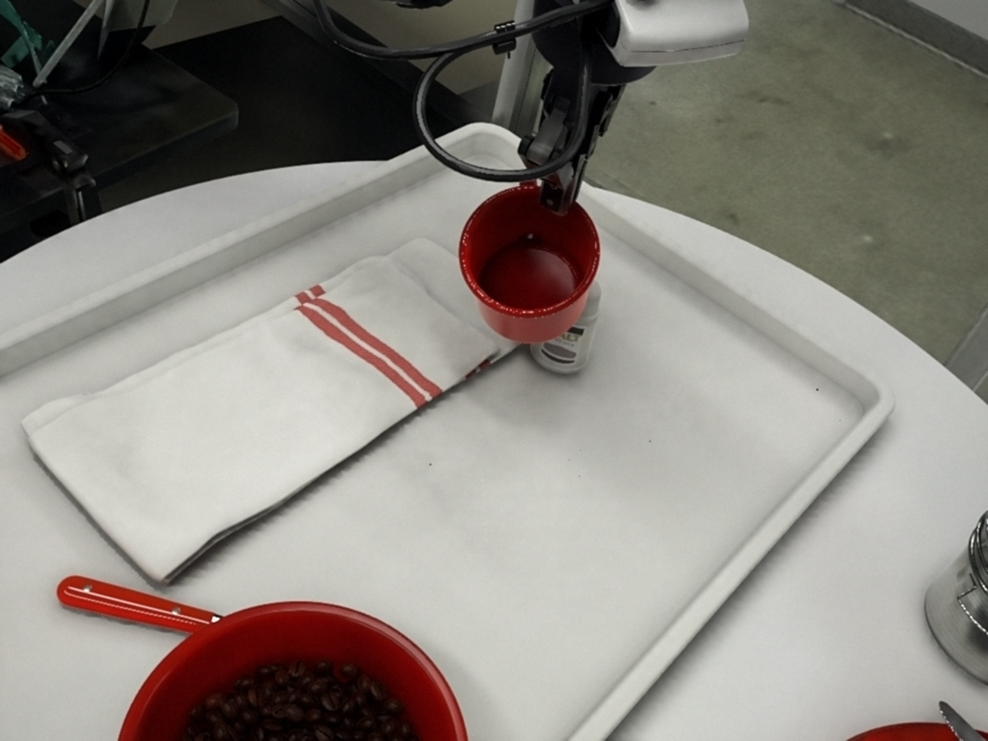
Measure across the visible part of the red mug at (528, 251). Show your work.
True size ≈ 10.8 cm
Endpoints: (501, 191), (565, 331)
Size in pixels = sqrt((565 - 501)^2 + (331 - 191)^2) = 154 px
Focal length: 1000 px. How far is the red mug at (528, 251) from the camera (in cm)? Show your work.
Depth = focal length * true size / size in pixels = 1000 * 10.8 / 154 = 70.1 cm
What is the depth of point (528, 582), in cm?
62.6
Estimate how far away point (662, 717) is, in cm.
58.5
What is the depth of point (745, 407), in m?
0.774
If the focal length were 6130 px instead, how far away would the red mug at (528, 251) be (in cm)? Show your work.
Depth = focal length * true size / size in pixels = 6130 * 10.8 / 154 = 429.9 cm
